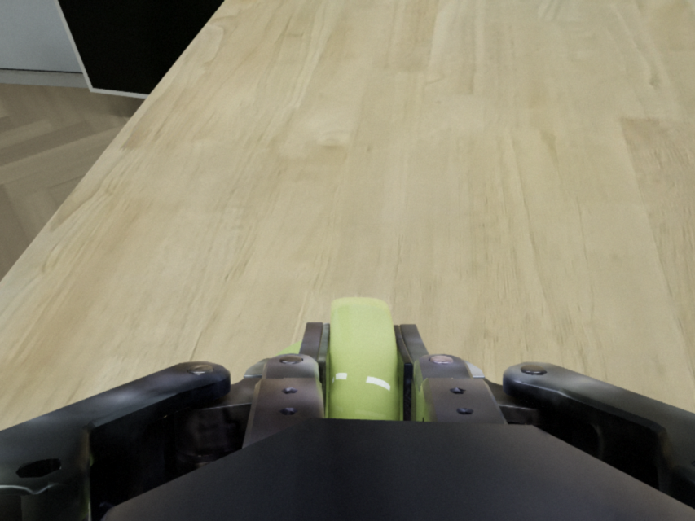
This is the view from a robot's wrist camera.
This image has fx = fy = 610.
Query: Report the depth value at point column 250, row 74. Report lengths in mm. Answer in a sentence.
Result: It's roughly 557 mm from the lens.
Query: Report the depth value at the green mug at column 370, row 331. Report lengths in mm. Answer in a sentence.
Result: It's roughly 157 mm from the lens.
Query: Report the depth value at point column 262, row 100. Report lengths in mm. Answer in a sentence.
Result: It's roughly 521 mm from the lens.
